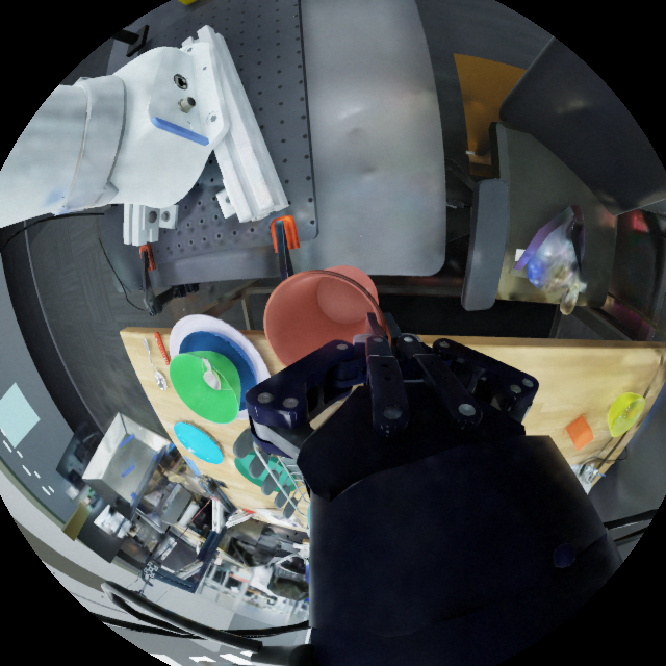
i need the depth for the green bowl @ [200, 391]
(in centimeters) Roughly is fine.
47 centimeters
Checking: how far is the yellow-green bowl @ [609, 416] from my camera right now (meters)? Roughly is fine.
0.31 meters
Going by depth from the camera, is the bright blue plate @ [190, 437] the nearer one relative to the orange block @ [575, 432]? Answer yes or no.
no
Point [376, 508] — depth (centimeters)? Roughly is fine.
4 centimeters
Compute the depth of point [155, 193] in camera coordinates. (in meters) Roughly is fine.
0.19 meters
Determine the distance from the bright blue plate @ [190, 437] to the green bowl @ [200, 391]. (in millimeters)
290 millimeters
